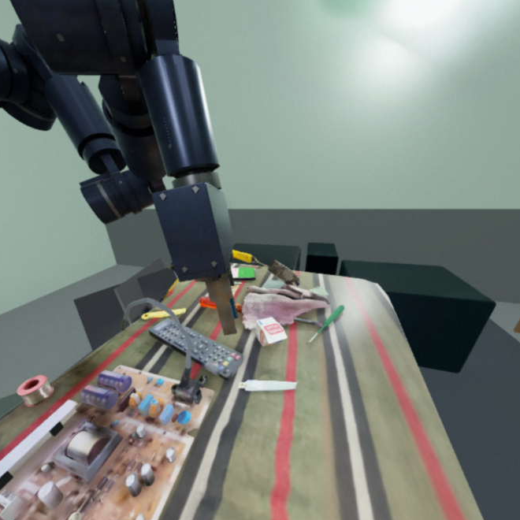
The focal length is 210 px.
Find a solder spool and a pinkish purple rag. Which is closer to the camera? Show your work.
Solder spool: pixel (35, 393), depth ≈ 26.3 cm
Pinkish purple rag: pixel (282, 296), depth ≈ 44.7 cm
Depths: 26.3 < 44.7
Closer: solder spool
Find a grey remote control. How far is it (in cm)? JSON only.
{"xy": [229, 358], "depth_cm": 30.9}
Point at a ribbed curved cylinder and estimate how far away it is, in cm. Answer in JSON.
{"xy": [280, 269], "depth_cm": 48.5}
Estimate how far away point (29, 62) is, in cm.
38.9
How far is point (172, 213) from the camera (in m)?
0.16
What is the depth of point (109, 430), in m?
0.22
